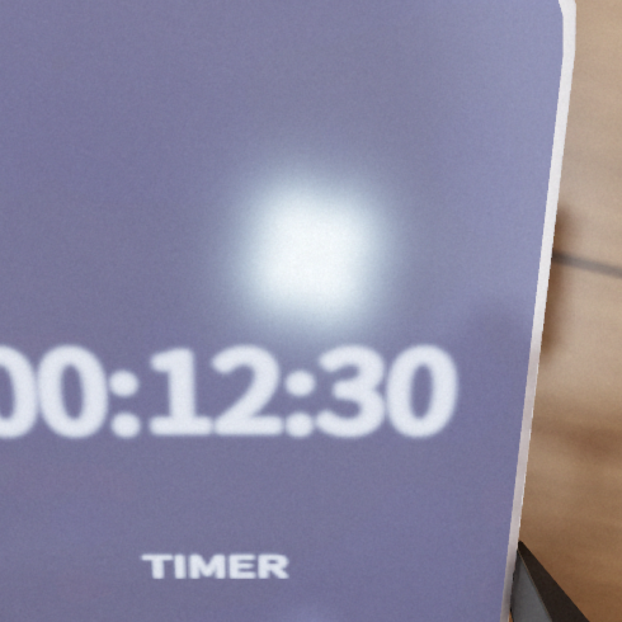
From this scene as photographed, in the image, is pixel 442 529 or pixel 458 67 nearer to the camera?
pixel 458 67

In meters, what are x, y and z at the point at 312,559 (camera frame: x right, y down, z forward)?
(0.000, 0.031, 0.109)

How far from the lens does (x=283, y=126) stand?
0.089 metres

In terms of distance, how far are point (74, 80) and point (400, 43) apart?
0.033 metres

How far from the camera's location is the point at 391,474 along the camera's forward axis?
0.346 ft

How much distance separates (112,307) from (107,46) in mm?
28

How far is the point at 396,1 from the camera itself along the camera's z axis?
0.085 m

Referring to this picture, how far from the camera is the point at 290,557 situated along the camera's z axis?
0.109m

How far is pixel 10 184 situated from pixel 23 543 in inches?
1.78

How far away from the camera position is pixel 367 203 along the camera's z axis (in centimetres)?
9.3

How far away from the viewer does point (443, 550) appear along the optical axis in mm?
110

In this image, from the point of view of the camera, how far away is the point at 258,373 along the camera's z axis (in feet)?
0.327

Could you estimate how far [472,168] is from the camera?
92 millimetres

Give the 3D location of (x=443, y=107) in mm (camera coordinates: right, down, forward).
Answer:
(14, -21, 90)
